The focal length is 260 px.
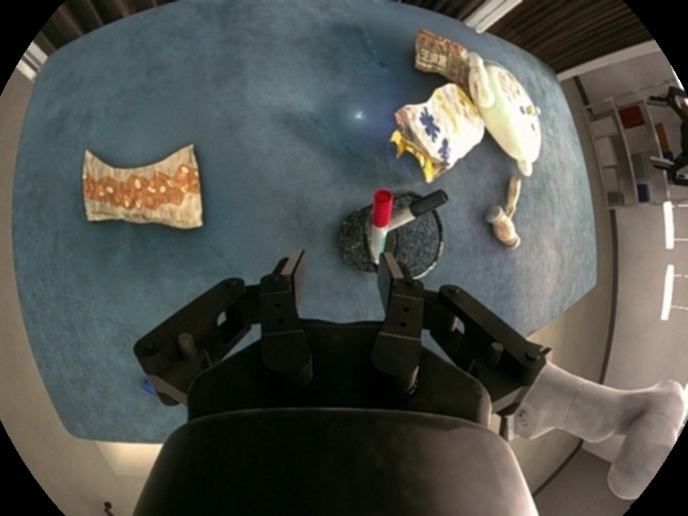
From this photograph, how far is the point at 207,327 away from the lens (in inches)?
3.35

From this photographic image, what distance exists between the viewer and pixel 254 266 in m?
0.295

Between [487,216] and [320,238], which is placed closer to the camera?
[320,238]

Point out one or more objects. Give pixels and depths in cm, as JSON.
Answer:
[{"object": "black mesh pen holder", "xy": [349, 225], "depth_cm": 28.8}, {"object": "beige toy", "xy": [501, 230], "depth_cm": 37.8}, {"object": "black capped marker", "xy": [403, 217], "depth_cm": 25.1}]

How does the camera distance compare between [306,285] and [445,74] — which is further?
[445,74]

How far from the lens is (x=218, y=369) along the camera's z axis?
2.44 inches

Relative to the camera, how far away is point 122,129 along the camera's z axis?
0.764ft

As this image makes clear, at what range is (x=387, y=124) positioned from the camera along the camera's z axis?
339 millimetres

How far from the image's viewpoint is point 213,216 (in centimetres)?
27.9

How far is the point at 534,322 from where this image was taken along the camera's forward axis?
45.1 centimetres

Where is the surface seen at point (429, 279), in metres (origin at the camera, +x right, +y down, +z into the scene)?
(0.123, 0.030, 0.363)

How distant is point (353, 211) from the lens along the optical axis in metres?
0.325

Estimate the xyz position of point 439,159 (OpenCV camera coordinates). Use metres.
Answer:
(0.126, -0.129, 0.313)

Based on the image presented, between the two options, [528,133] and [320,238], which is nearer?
[320,238]

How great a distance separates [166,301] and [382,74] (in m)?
0.441

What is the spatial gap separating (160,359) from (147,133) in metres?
0.333

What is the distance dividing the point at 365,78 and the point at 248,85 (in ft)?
0.564

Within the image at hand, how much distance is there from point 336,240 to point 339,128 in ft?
0.495
